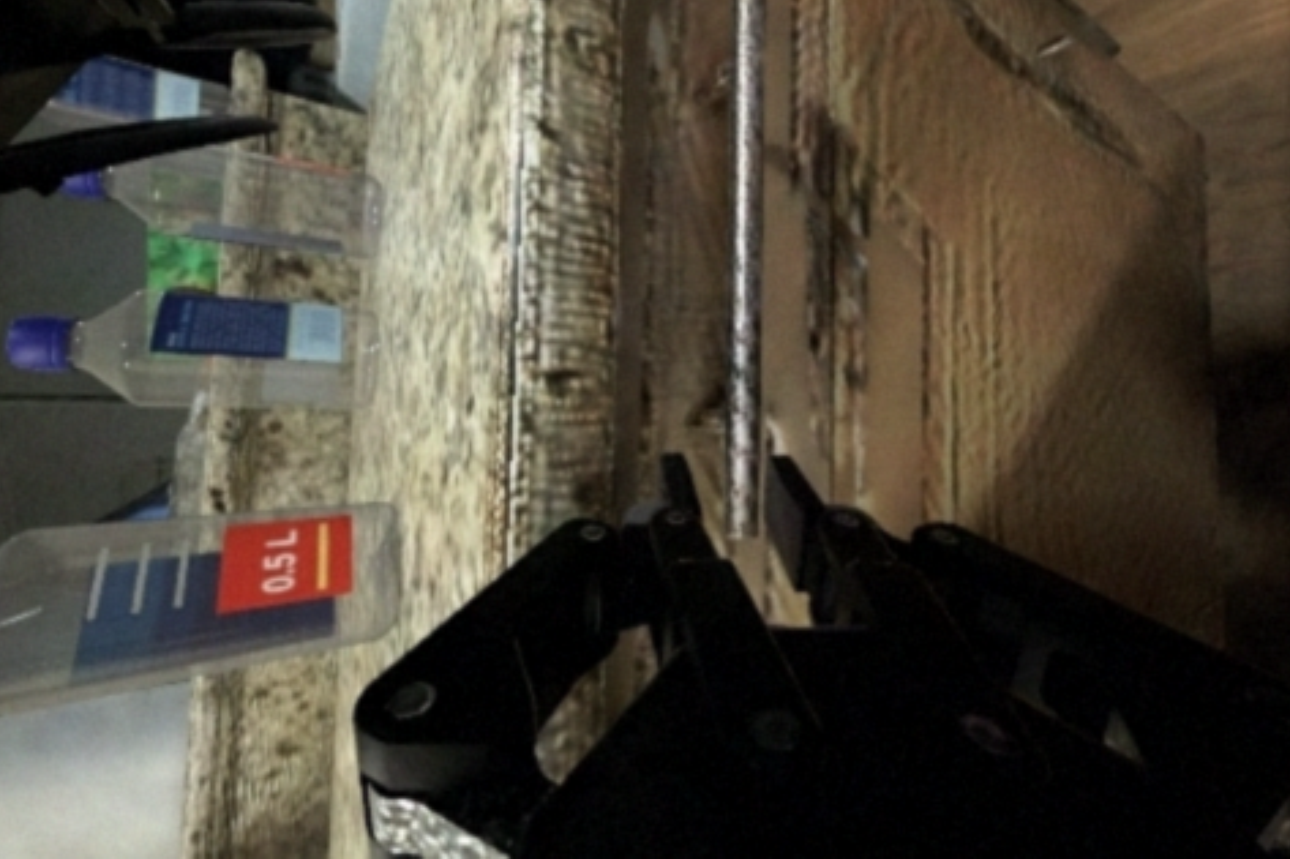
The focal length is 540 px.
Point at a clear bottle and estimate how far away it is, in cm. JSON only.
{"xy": [165, 593], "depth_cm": 20.5}
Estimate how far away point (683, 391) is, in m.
0.20
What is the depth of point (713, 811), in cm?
6.1
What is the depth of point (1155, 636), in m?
0.09
